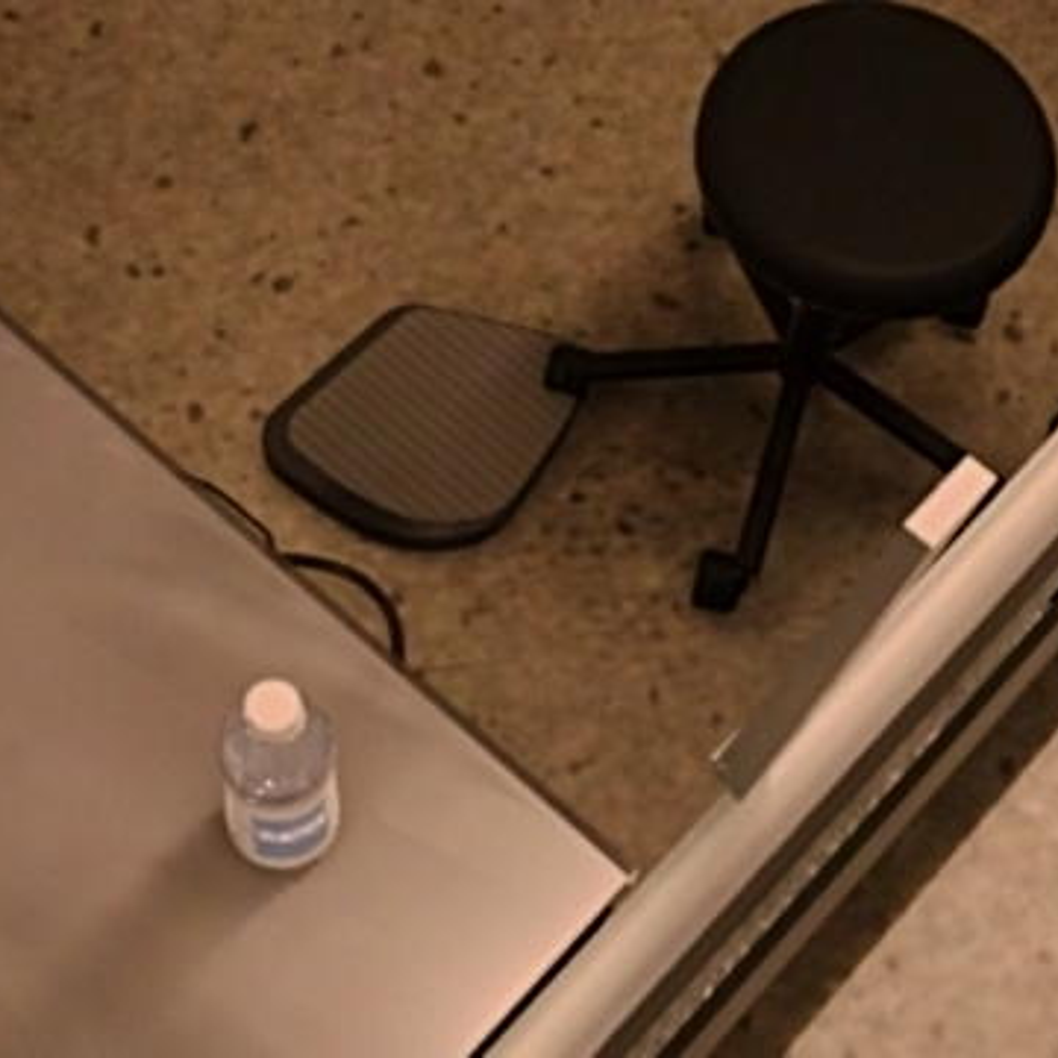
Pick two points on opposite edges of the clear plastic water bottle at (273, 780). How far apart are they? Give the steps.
True span ≈ 6.1 cm
Opposite edges: (223, 783), (334, 778)
Apparent span = sqrt((334 - 223)^2 + (783 - 778)^2) = 111 px
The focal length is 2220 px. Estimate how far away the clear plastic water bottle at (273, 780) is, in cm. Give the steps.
Depth = focal length * true span / apparent span = 2220 * 6.1 / 111 = 122.0 cm
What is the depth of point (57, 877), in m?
1.336
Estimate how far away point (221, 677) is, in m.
1.402
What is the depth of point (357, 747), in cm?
139.2
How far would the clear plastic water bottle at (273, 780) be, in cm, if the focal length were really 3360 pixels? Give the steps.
Depth = focal length * true span / apparent span = 3360 * 6.1 / 111 = 184.6 cm
